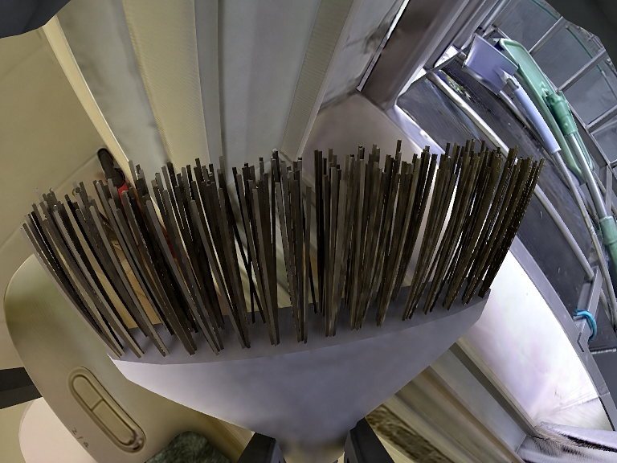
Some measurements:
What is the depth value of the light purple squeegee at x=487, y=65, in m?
Roughly 0.357 m
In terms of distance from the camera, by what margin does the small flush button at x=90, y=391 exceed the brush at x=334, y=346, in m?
Roughly 0.191 m
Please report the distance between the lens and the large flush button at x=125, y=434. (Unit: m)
Roughly 0.232 m
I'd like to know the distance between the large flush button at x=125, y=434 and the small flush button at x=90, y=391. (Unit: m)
Roughly 0.060 m
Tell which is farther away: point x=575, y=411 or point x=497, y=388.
Point x=575, y=411
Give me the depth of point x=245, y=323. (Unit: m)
Roughly 0.043 m
